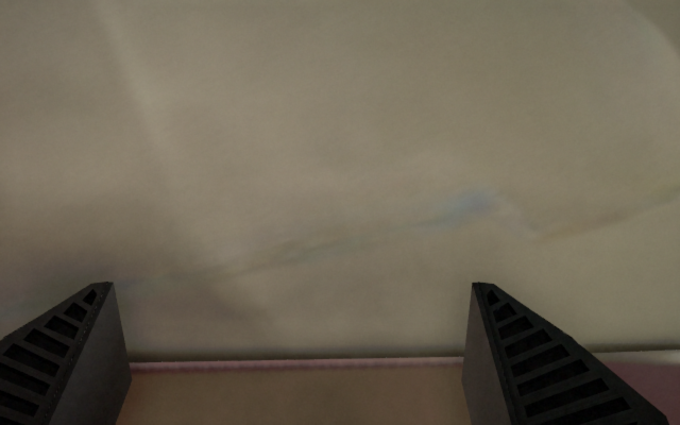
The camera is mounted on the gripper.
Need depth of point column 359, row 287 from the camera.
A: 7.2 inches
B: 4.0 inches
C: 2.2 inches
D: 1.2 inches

A

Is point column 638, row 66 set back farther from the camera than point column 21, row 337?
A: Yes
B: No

A

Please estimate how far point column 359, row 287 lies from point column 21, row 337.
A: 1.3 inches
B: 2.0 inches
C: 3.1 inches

C

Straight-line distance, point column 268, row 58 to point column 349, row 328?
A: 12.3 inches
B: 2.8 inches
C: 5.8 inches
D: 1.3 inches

B

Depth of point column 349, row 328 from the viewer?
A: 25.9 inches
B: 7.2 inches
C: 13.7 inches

B

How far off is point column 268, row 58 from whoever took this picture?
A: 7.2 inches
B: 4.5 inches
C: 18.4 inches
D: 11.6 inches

A

